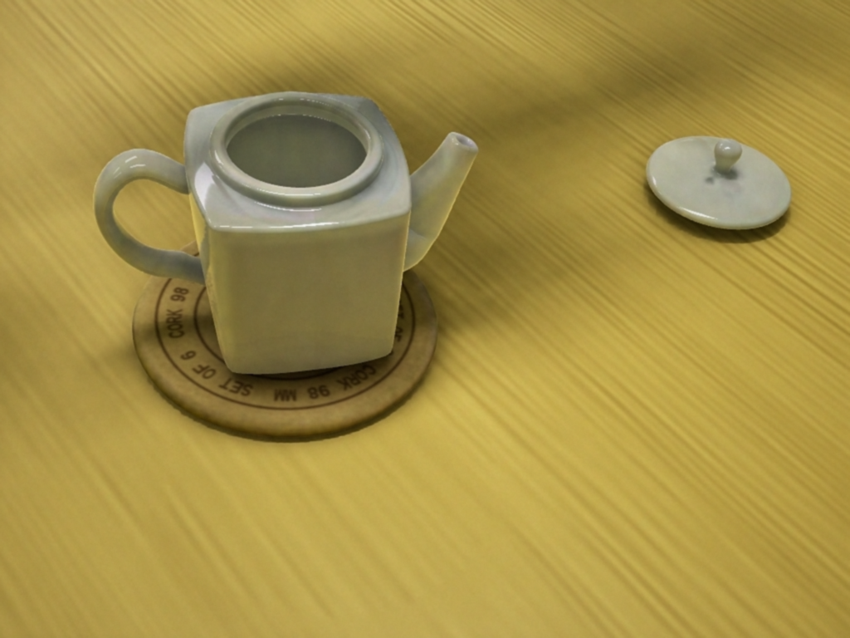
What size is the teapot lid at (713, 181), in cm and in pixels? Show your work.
True size: about 5.5 cm
Opposite edges: (646, 173), (790, 191)
Size in pixels = sqrt((790 - 646)^2 + (191 - 173)^2) = 145 px
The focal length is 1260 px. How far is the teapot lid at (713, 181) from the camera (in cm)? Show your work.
Depth = focal length * true size / size in pixels = 1260 * 5.5 / 145 = 47.8 cm
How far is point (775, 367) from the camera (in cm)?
42.2
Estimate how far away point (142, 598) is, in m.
0.337
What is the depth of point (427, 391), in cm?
40.0
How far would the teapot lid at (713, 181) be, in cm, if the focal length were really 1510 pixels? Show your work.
Depth = focal length * true size / size in pixels = 1510 * 5.5 / 145 = 57.3 cm
